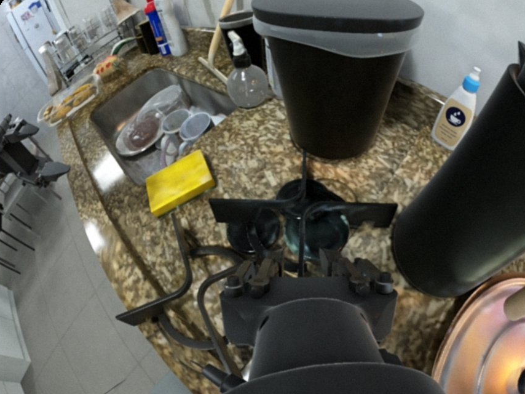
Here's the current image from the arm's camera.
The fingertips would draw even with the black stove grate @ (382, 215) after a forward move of 5.8 cm.
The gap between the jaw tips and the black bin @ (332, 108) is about 17.6 cm.
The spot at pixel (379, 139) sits 28.3 cm from the gripper's fingertips.
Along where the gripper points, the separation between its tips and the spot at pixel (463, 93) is 6.1 cm.
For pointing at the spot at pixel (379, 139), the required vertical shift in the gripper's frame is up.
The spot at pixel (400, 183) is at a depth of 34.0 cm.
